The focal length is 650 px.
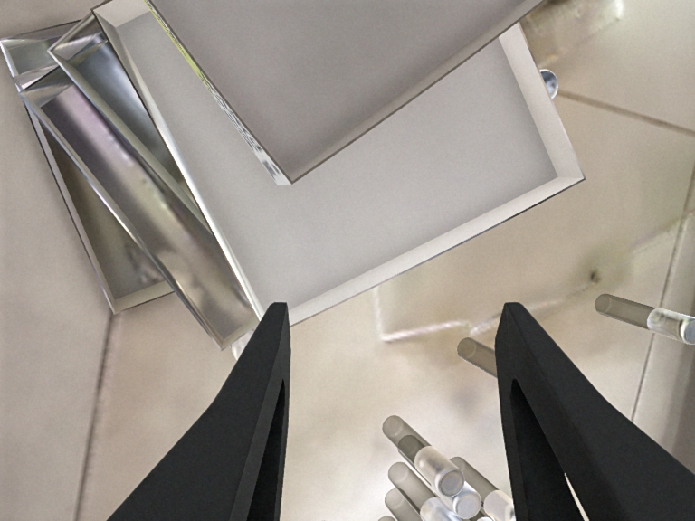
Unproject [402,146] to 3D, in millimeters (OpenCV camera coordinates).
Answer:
(24, -50, 283)

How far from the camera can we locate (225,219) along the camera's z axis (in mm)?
282

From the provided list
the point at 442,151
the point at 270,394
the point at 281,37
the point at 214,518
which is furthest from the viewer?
the point at 442,151

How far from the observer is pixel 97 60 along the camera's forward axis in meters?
0.293

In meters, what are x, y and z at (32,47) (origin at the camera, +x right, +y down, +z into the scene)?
(-0.162, -0.109, 0.332)

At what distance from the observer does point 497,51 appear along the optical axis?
28.0 cm

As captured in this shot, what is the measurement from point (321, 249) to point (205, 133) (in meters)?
0.070

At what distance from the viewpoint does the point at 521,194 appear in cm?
29.0

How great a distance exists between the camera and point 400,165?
0.284m

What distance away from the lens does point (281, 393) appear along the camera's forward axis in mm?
124

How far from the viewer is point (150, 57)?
0.270 metres

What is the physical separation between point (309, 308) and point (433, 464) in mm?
154

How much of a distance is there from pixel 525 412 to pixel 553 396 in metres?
0.024

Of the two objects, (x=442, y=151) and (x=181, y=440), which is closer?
(x=181, y=440)

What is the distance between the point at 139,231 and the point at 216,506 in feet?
0.836

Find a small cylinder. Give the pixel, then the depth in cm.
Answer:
(682,333), 41.0 cm

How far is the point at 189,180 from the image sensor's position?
260 mm

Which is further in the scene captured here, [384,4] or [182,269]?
[182,269]
